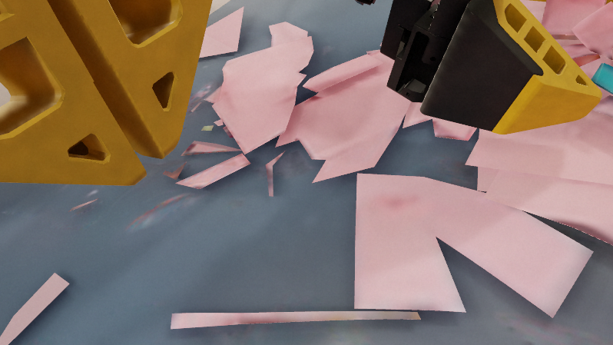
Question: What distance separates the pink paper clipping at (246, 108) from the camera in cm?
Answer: About 27.0 cm.

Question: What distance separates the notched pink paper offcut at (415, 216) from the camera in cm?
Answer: About 17.7 cm.

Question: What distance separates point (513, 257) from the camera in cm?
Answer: About 15.1 cm.

